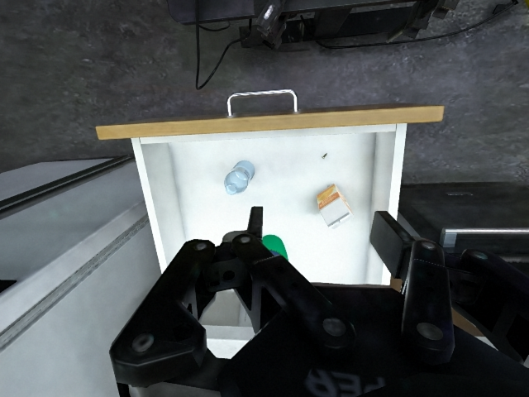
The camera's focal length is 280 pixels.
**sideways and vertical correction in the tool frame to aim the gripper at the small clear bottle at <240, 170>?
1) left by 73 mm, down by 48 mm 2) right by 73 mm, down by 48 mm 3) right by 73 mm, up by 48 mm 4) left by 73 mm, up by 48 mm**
1

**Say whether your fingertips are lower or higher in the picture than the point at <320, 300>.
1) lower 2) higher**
2

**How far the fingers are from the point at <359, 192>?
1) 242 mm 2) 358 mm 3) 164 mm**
2

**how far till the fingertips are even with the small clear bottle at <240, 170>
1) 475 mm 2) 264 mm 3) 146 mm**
2

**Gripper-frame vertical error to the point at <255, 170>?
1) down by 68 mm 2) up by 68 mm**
1

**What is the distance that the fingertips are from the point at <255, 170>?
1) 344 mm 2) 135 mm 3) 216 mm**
1

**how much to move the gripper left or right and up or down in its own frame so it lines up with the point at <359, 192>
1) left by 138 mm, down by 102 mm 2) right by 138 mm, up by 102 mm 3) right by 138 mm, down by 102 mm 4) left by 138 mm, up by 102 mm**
3

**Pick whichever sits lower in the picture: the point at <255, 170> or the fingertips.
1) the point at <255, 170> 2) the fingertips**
2

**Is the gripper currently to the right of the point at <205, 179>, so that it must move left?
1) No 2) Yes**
2

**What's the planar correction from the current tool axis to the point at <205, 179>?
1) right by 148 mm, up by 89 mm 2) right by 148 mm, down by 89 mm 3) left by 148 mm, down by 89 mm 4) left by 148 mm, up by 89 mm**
3

